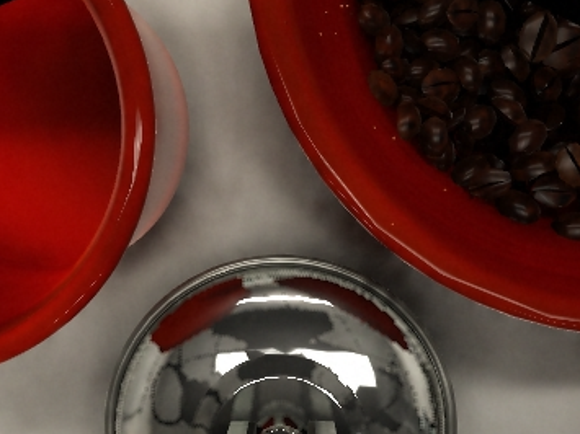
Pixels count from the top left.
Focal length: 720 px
the surface at column 366, row 33-the surface at column 356, row 121 closer to camera = surface at column 356, row 121
the surface at column 366, row 33 to the surface at column 187, row 72 straight line (cm) = 5.0
the surface at column 187, row 72 range from camera (cm) = 19.7
depth at the surface at column 477, row 261 (cm) = 14.9
the surface at column 40, row 113 observed depth (cm) = 19.8
